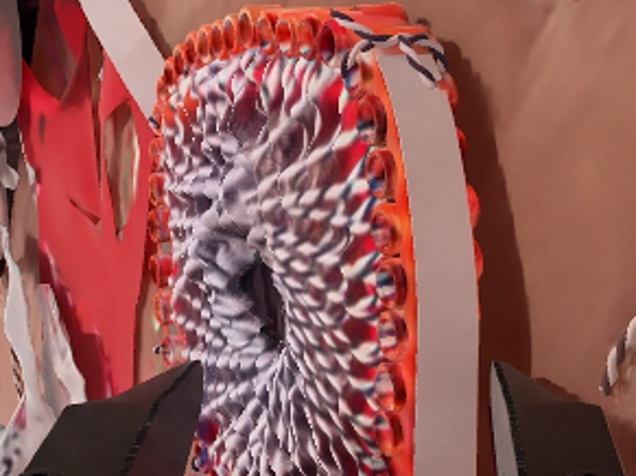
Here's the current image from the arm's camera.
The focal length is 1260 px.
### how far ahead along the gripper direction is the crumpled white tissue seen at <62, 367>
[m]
0.209 m more.

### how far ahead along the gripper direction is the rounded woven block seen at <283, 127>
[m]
0.033 m more.

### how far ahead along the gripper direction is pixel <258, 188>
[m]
0.035 m more.

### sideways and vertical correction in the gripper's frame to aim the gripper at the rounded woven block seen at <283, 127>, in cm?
It's 1.3 cm left and 3.5 cm up in the gripper's frame.

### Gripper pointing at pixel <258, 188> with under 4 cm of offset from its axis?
Yes

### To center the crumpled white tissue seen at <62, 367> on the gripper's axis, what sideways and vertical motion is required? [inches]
The in-plane displacement from the gripper axis to the crumpled white tissue seen at <62, 367> amounts to 4.3 in left and 3.3 in down.

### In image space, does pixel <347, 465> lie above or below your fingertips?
In the camera image, pixel <347, 465> is below the fingertips.

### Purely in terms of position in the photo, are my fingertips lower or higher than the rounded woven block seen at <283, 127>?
The fingertips are lower in the photo.

